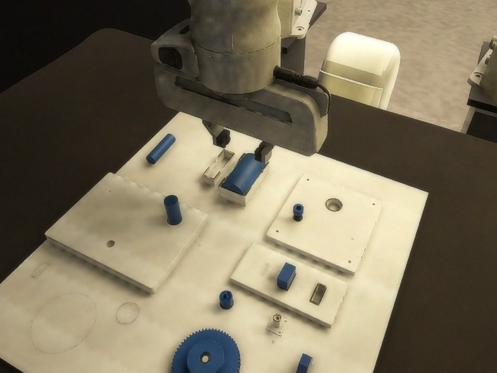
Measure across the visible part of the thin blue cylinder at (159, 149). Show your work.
Actual size ~ 5.1 cm
Edge pixels: (148, 162), (173, 135)
Size in pixels = sqrt((173 - 148)**2 + (162 - 135)**2) = 37 px
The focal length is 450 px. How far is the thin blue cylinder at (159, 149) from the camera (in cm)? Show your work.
Distance from the camera = focal length * actual size / size in pixels = 450 * 5.1 / 37 = 62.0 cm
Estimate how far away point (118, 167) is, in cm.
61.1
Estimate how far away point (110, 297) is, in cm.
46.8
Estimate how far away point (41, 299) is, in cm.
46.4
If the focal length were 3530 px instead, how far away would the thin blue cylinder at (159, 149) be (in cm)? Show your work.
Distance from the camera = focal length * actual size / size in pixels = 3530 * 5.1 / 37 = 486.6 cm
